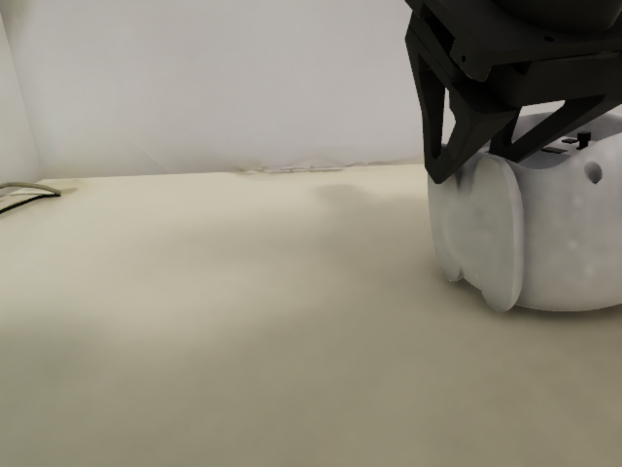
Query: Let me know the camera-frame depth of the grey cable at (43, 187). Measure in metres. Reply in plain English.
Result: Its depth is about 0.600 m.
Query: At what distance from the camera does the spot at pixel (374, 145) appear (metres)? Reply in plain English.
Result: Around 0.616 m.
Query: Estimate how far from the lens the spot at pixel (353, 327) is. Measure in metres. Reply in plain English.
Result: Somewhere near 0.285 m.
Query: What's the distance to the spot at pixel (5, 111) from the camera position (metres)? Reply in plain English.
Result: Its depth is about 0.645 m.
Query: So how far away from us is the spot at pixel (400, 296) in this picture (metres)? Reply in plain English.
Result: Maybe 0.314 m.
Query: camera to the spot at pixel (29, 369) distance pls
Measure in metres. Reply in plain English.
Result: The spot at pixel (29, 369) sits about 0.273 m away.
